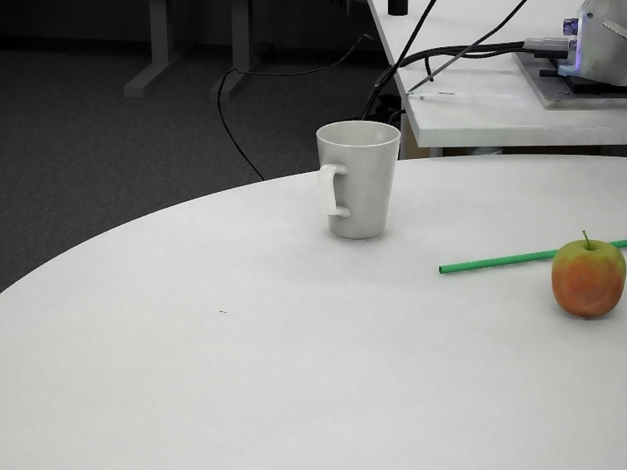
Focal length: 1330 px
Relative to the camera, the green straw at pixel x=515, y=258 sits at a depth of 134 centimetres.
In terms of distance to the camera, between the white cup at pixel x=346, y=171 and the spot at x=319, y=384 the larger belongs to the white cup at pixel x=346, y=171.
The spot at x=370, y=160 appears at a camera distance of 136 centimetres.
